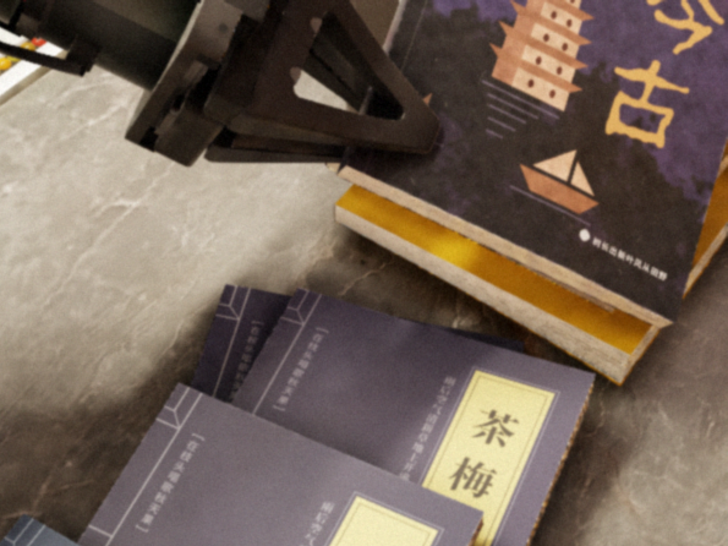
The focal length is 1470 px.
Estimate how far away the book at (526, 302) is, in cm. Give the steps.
Actual size ~ 14.8 cm
Edge pixels: (334, 212), (641, 357)
Size in the image = sqrt((641 - 334)**2 + (357 - 212)**2) = 340 px
Distance = focal length * actual size / size in the image = 1470 * 14.8 / 340 = 64.0 cm
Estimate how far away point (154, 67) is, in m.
0.52
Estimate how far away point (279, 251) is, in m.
0.66
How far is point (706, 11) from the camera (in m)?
0.60
